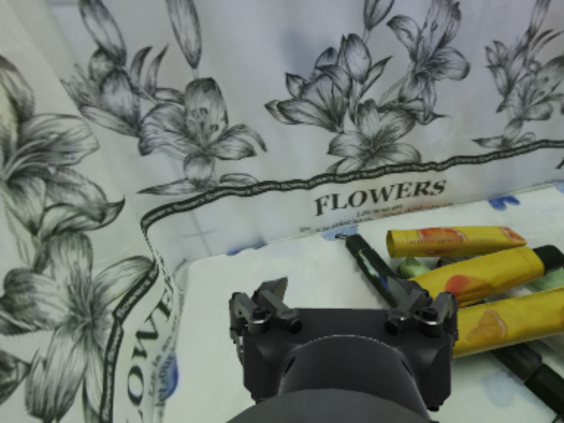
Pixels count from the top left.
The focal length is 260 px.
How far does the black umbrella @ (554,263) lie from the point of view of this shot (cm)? 33.1 centimeters.
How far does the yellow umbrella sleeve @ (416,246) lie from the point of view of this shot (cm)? 38.9 centimeters.
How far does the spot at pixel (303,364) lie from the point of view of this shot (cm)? 8.2 centimeters.
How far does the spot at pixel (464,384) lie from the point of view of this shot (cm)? 31.2 centimeters.
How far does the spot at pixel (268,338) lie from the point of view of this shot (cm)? 11.3 centimeters.
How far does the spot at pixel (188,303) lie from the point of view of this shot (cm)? 47.5 centimeters.
